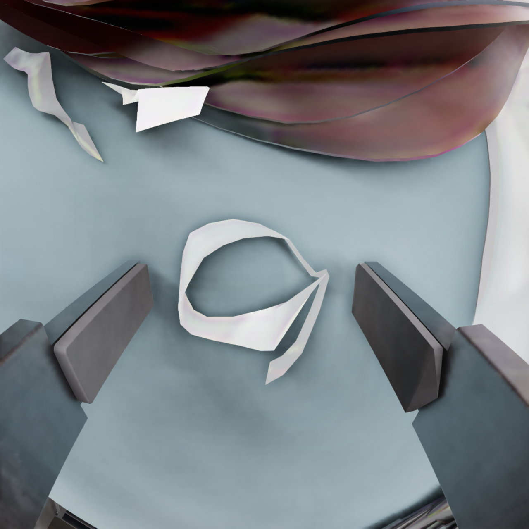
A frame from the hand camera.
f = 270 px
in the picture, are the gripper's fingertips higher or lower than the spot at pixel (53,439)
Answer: higher
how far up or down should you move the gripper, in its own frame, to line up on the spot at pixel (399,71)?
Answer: 69 millimetres up
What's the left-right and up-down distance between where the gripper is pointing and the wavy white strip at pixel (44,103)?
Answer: 81 millimetres to the left / 68 millimetres up
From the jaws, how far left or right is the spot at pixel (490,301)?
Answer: 103 millimetres to the right
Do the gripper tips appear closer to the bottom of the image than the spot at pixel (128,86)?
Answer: yes
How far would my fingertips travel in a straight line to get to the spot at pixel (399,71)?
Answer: approximately 84 millimetres
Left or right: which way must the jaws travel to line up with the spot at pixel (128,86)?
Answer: left
